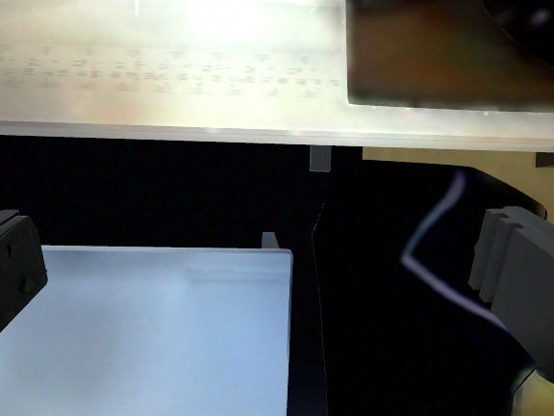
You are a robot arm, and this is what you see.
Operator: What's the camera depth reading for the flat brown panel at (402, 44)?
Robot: It's 22.0 centimetres away.
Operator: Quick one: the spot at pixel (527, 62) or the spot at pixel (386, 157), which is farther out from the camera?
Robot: The spot at pixel (386, 157) is the more distant one.
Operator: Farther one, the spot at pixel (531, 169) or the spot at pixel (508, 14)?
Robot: The farther one is the spot at pixel (531, 169).
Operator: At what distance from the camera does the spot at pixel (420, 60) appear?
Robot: Somewhere near 22.1 centimetres.
